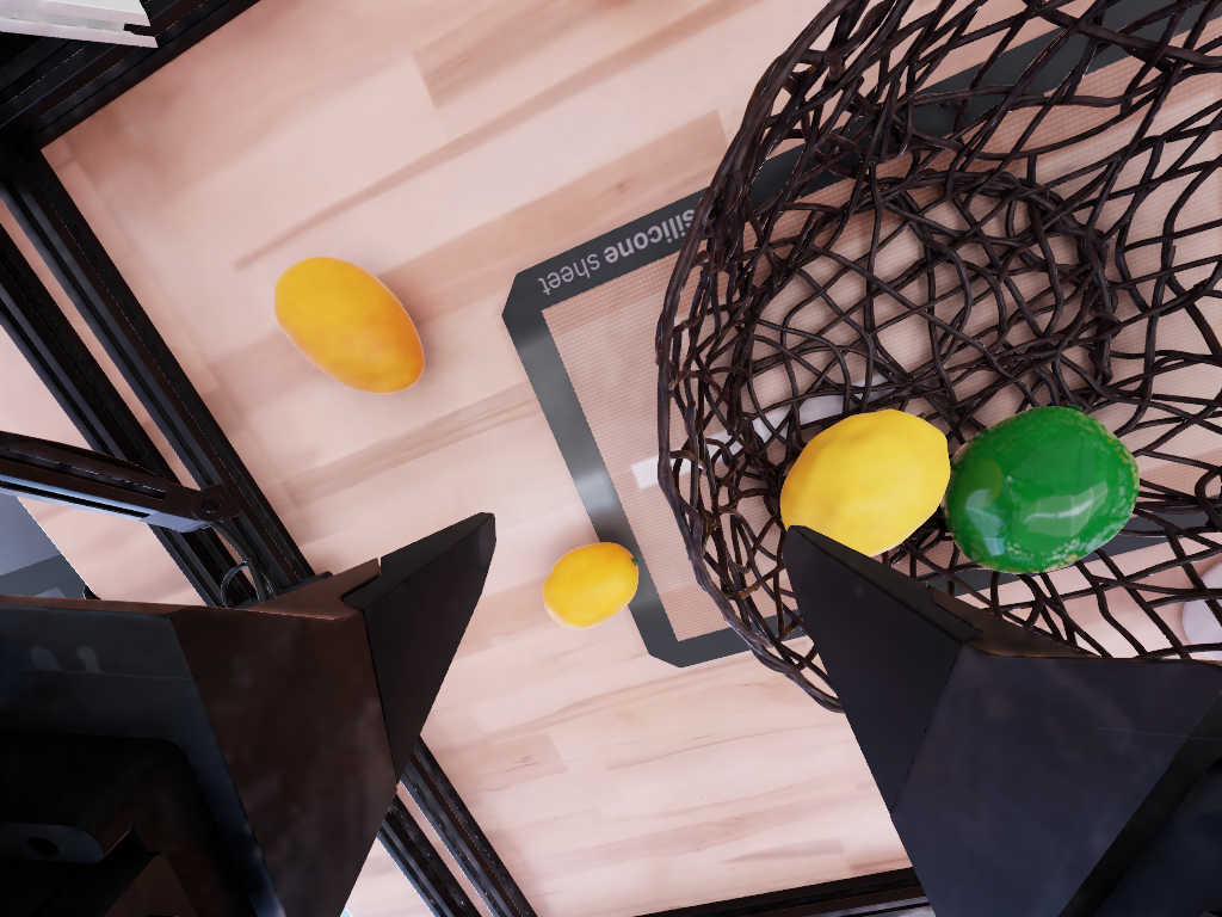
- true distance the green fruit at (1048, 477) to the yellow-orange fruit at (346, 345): 34.0 cm
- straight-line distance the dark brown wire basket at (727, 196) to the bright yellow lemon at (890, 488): 14.7 cm
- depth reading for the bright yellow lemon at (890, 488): 18.6 cm
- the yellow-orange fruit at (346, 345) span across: 5.6 cm
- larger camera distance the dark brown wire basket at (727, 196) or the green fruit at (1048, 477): the green fruit
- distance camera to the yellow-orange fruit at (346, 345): 20.5 cm
